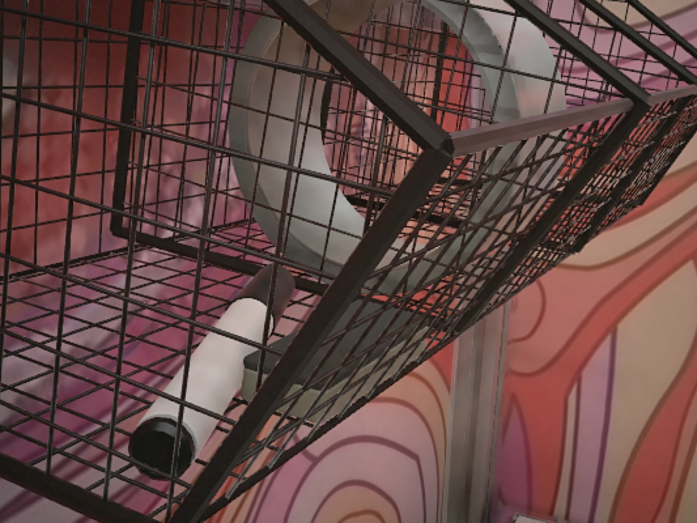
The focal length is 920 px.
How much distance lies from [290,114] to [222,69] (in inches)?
6.68

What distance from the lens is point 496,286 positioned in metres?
0.23

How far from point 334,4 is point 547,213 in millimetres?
92

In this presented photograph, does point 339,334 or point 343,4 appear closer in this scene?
point 339,334

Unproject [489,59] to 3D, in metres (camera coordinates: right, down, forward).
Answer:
(0.036, -0.051, 0.232)

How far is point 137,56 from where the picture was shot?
0.888ft

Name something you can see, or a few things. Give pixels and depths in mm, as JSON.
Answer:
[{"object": "black wire basket", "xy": [432, 151], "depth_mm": 109}]

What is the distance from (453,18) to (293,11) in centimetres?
12.8

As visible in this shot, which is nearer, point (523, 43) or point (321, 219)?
point (523, 43)

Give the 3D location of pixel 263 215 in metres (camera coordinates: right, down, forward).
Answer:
(-0.026, -0.014, 0.277)

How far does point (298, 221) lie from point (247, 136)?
0.03 m

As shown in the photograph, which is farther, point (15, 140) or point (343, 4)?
point (343, 4)

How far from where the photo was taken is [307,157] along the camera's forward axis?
300 millimetres

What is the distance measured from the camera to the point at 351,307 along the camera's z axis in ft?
0.74

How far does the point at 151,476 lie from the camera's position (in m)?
0.15

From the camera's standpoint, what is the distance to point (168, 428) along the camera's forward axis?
15.2 cm

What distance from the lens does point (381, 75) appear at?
0.369 feet

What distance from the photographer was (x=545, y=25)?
0.699ft
